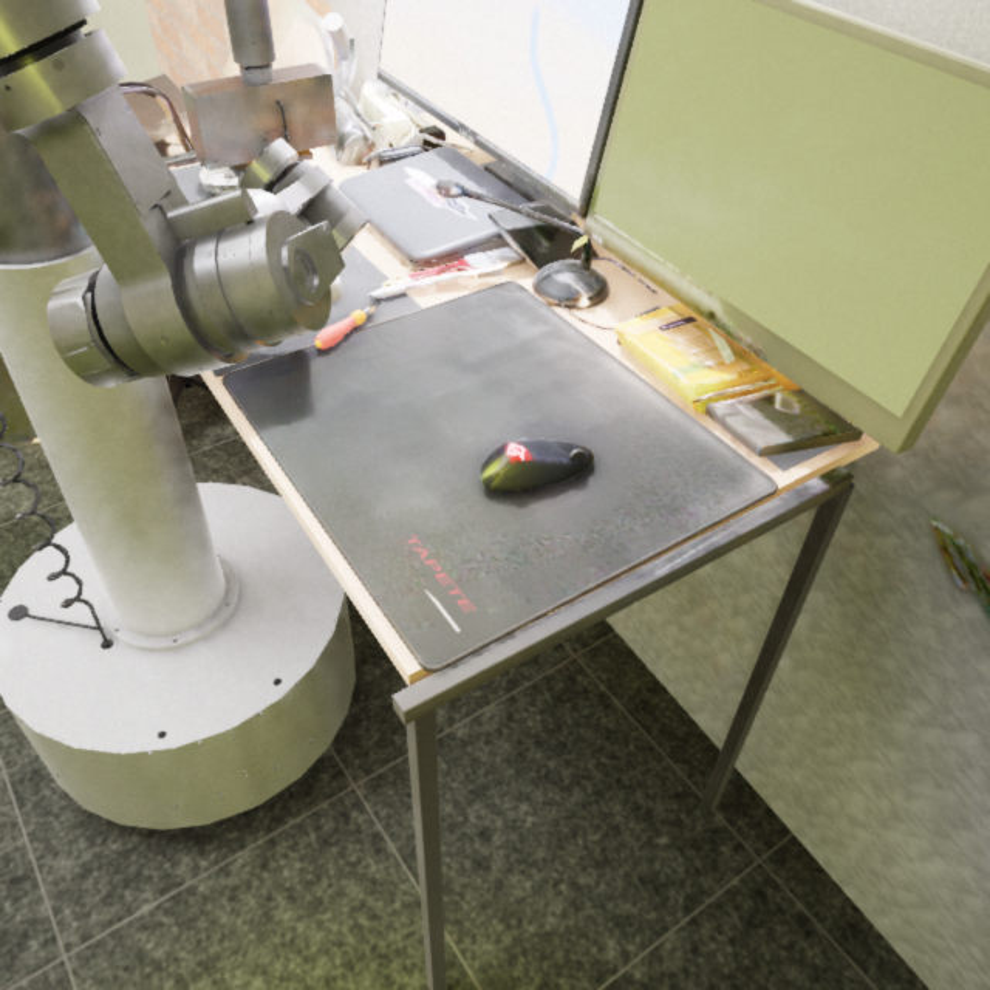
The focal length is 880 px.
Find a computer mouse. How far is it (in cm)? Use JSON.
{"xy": [565, 461], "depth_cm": 86.7}
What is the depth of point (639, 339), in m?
1.012
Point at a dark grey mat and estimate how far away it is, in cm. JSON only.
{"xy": [454, 543], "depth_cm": 81.3}
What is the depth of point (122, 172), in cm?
43.5
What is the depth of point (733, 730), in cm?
124.8
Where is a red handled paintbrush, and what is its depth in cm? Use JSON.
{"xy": [497, 256], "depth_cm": 117.1}
